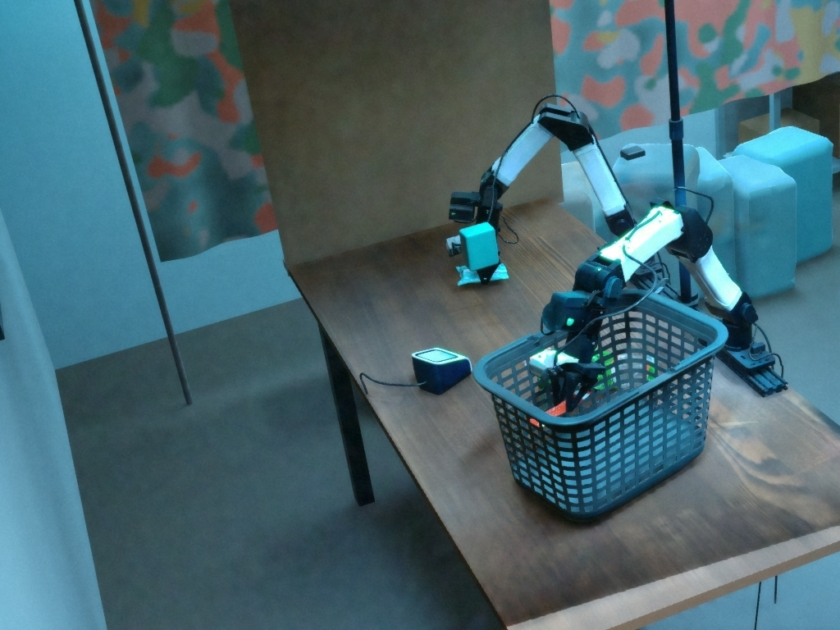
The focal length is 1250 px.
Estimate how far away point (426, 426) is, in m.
2.704
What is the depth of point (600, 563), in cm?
224.4
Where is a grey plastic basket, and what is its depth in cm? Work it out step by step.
Pixel: (617, 457)
Edge pixels: (506, 449), (713, 366)
Apparent span = √((713 - 506)² + (449 - 366)²) = 223 px
Physical span ≈ 41.7 cm
Depth = focal length × physical span / apparent span = 1250 × 41.7 / 223 = 233.7 cm
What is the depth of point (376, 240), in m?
3.540
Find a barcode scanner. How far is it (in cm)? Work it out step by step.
Pixel: (437, 376)
Edge pixels: (416, 376), (470, 363)
Apparent span = √((470 - 416)² + (376 - 363)²) = 56 px
Physical span ≈ 12.9 cm
Depth = focal length × physical span / apparent span = 1250 × 12.9 / 56 = 287.9 cm
